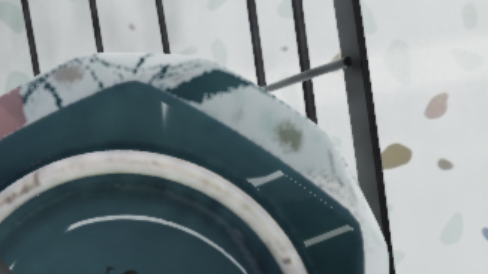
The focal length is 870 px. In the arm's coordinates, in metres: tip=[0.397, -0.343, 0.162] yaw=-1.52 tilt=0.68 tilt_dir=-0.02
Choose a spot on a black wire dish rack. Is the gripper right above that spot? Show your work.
Black wire dish rack: pixel (354, 74)
Where the gripper would land: (110, 194)
Offset right in the image ~ 0.059 m
Offset up in the image ~ 0.038 m
Image right, in the arm's axes = (cos(yaw), sin(yaw)) = (cos(-1.52), sin(-1.52)) = (0.051, -0.999)
Image up, in the arm's axes = (-sin(yaw), cos(yaw)) = (0.999, 0.051)
Move = offset right * image right + offset up * image up = 0.059 * (0.051, -0.999) + 0.038 * (0.999, 0.051) = (0.041, -0.057) m
New position = tip + move = (0.397, -0.343) + (0.041, -0.057) = (0.438, -0.400) m
Length of the move = sqrt(0.041**2 + (-0.057)**2) = 0.070 m
Lined up (within 0.02 m)? 0.070 >= 0.02, so no
